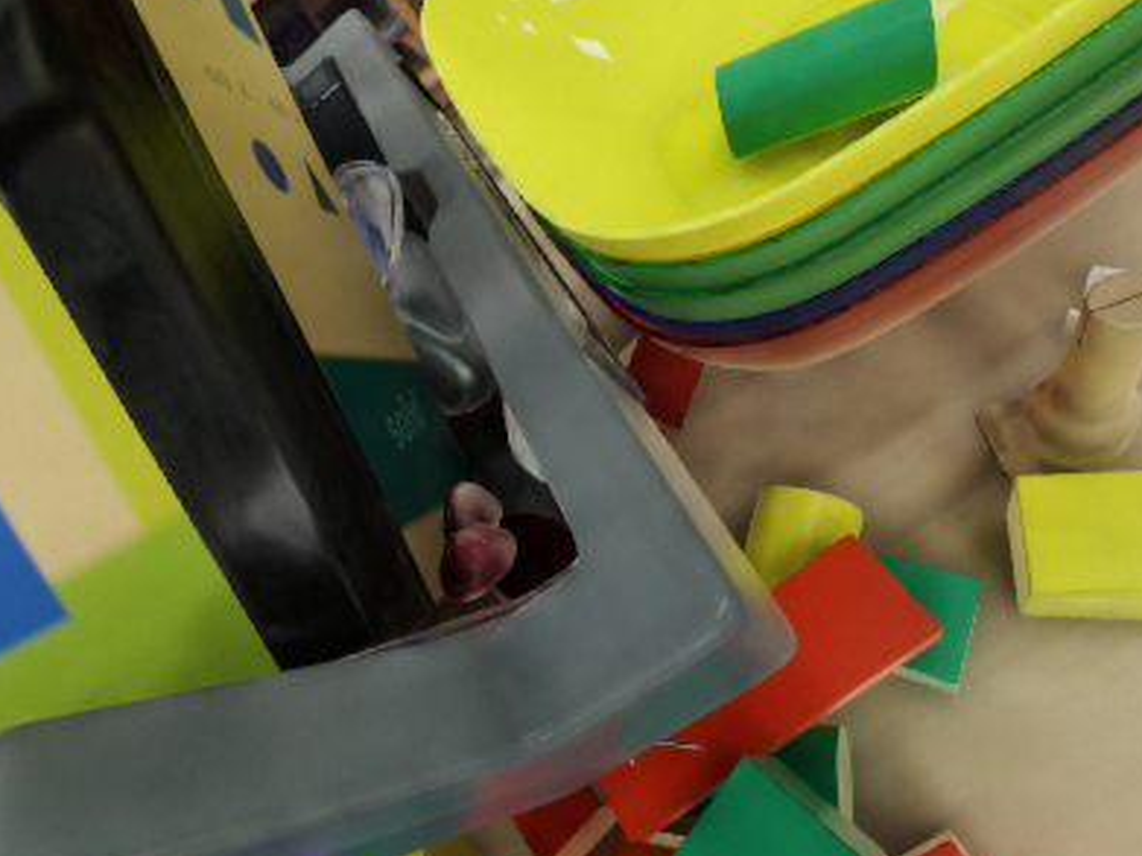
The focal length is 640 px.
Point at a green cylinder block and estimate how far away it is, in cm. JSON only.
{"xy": [772, 77], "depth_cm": 19.3}
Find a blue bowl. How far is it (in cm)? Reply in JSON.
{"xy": [769, 322], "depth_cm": 13.6}
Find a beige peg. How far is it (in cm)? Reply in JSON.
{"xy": [1026, 428], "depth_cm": 17.0}
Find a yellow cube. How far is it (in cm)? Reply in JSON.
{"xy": [1125, 565], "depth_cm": 14.0}
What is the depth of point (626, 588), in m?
0.095
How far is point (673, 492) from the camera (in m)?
0.099
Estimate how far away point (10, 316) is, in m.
0.119
